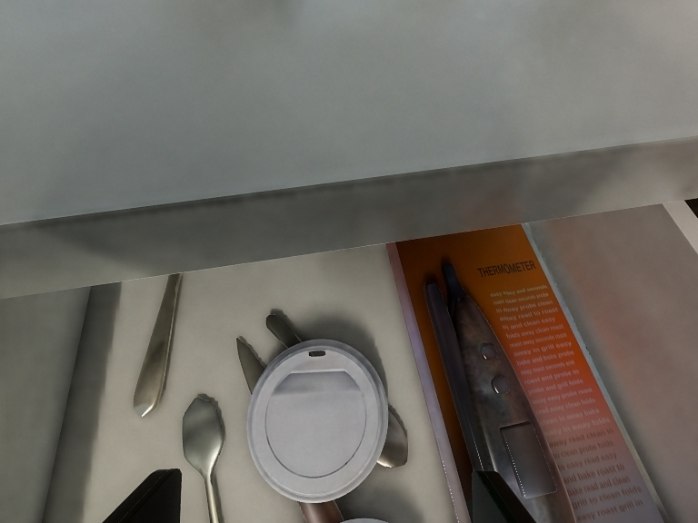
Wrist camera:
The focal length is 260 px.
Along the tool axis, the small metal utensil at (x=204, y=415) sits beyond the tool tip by 9.9 cm.
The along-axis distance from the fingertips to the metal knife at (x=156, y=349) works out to 11.1 cm.
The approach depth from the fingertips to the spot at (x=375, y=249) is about 14.2 cm.
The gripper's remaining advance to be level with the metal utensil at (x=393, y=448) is 9.1 cm.
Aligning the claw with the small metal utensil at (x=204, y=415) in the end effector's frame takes 9.3 cm to the left and 3.6 cm down.
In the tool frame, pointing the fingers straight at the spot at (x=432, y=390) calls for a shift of 6.4 cm to the right and 2.1 cm down.
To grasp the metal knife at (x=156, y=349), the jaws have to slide left.
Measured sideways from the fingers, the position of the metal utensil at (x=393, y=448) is 3.5 cm to the right.
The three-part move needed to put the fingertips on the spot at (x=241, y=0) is 3.2 cm to the left, 15.6 cm up and 0.6 cm forward.
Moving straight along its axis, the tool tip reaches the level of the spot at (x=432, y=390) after 10.3 cm.
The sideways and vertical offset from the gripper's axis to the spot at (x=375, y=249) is 2.9 cm to the right and 8.2 cm up.
